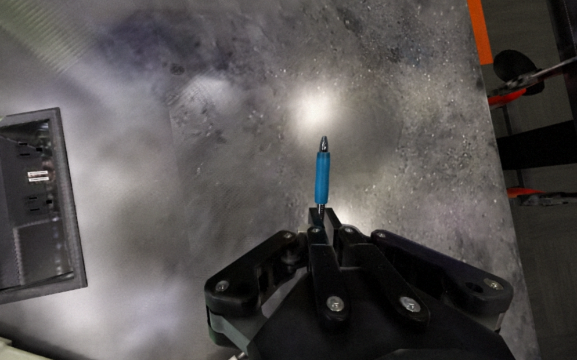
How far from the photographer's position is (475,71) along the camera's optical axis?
27.0cm

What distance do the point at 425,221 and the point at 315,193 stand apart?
194mm

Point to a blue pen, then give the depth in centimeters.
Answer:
[321, 175], 15.1 centimeters

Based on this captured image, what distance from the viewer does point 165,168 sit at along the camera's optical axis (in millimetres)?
244

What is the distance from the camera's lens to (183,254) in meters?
0.241

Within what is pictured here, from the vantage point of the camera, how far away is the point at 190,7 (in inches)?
10.00

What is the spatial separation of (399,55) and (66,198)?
18.52 inches

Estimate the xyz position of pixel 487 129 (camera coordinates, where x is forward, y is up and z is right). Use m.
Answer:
(0.268, 0.069, 0.273)

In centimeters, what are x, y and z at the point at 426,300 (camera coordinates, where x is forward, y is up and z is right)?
(7.5, -4.7, 5.3)

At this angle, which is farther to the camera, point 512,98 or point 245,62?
point 512,98

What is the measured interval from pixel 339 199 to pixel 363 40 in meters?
0.220

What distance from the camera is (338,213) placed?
0.253m

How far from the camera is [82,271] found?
0.232m

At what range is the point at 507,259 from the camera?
262 mm

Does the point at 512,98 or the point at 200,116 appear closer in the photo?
the point at 200,116

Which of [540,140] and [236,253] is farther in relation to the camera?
[540,140]

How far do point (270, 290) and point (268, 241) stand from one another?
2.5 centimetres

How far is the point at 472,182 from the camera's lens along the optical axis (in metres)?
0.264
